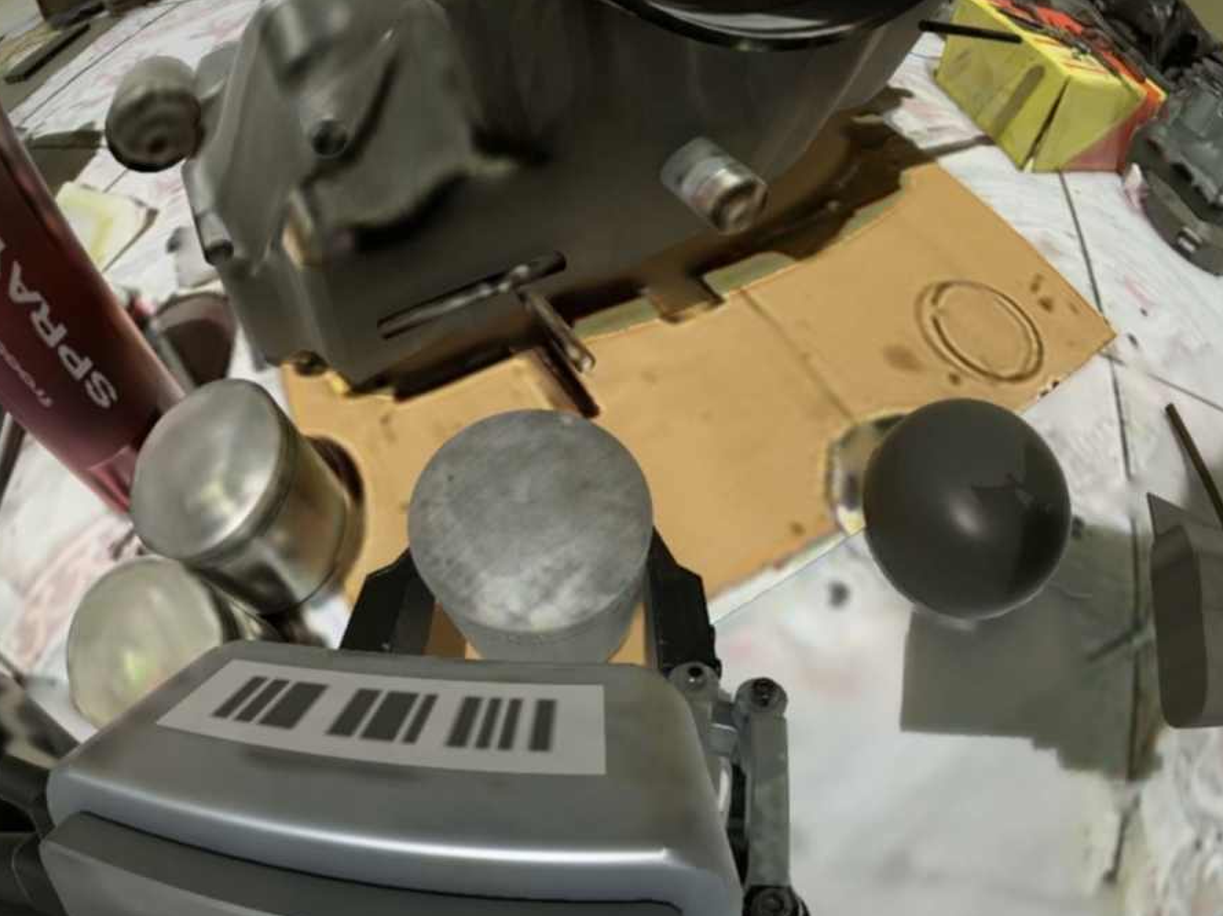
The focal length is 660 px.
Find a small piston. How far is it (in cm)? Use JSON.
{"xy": [255, 466], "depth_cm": 16.4}
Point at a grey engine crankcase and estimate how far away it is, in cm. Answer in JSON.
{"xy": [410, 189], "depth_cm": 15.4}
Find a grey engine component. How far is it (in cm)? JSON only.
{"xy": [1218, 139], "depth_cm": 25.5}
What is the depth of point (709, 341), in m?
0.25
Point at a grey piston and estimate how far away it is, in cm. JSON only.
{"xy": [561, 491], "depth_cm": 13.9}
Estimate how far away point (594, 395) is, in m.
0.24
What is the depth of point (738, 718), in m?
0.11
